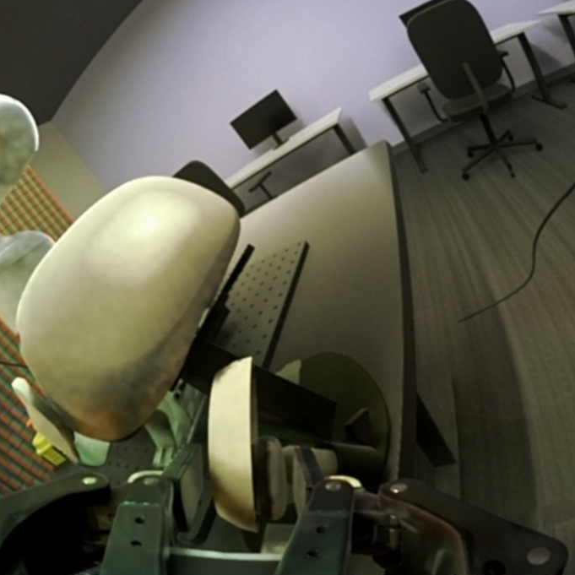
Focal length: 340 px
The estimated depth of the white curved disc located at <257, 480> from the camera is 14.9 centimetres.
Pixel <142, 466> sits 32.7 centimetres from the camera.
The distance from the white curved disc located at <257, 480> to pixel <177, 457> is 5.6 centimetres.
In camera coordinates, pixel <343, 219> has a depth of 55.4 centimetres.
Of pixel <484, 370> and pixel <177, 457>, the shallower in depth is pixel <177, 457>.
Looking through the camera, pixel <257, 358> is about 37.0 centimetres away.
